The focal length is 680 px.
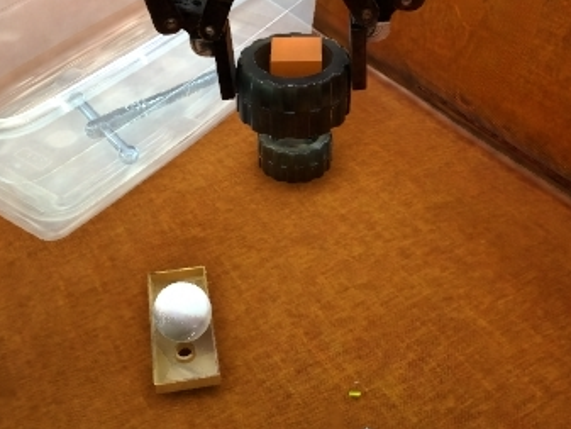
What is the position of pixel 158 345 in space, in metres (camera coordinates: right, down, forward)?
(-0.081, 0.083, 0.430)

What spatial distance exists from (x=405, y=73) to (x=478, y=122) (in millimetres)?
93

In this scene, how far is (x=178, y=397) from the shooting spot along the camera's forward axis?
1.336ft

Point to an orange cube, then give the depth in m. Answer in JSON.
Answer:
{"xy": [288, 60], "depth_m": 0.335}

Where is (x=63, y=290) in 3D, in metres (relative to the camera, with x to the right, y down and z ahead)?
(-0.156, 0.054, 0.465)

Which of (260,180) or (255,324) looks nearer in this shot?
(255,324)

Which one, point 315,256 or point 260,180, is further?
point 260,180

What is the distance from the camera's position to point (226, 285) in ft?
1.53

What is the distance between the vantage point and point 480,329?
442 mm

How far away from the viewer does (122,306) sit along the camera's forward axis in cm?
45.5

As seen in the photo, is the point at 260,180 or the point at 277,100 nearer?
the point at 277,100

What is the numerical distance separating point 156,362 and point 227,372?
45 millimetres

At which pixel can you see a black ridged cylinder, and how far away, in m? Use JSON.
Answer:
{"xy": [312, 102], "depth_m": 0.336}

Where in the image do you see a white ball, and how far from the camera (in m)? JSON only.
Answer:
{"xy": [175, 323], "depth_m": 0.407}

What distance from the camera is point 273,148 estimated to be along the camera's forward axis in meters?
0.53

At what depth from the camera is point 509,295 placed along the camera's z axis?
46.2cm

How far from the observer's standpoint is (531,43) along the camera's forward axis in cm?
50.4

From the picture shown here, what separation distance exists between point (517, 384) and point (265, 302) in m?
0.16

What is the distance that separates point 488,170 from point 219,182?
21.5cm

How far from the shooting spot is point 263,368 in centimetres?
42.2
